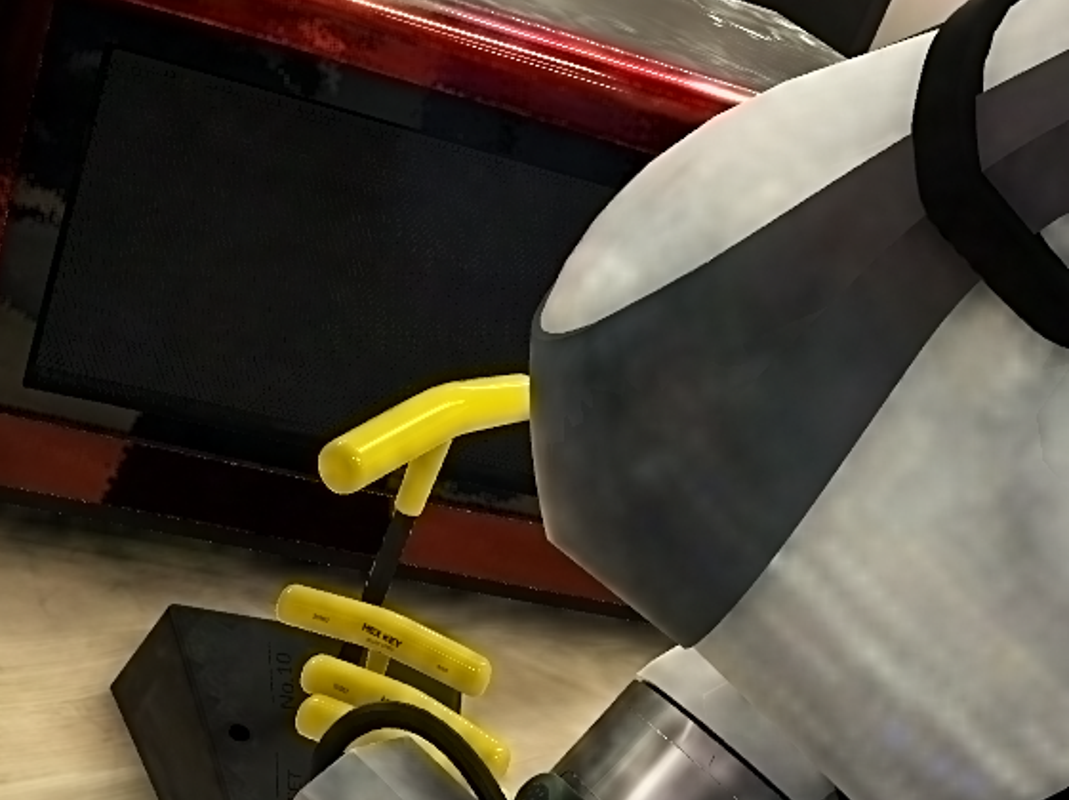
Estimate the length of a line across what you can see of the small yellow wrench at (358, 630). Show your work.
Real span ≈ 7.8 cm
Opposite edges: (280, 597), (485, 685)
Apparent span = sqrt((485 - 280)^2 + (685 - 597)^2) = 223 px
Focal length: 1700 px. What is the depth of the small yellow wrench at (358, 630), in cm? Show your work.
Distance = focal length * real span / apparent span = 1700 * 7.8 / 223 = 59.5 cm
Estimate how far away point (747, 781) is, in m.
0.336
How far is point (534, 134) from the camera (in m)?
0.722
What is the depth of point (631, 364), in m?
0.243
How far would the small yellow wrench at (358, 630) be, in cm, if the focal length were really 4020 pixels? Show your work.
Distance = focal length * real span / apparent span = 4020 * 7.8 / 223 = 140.6 cm
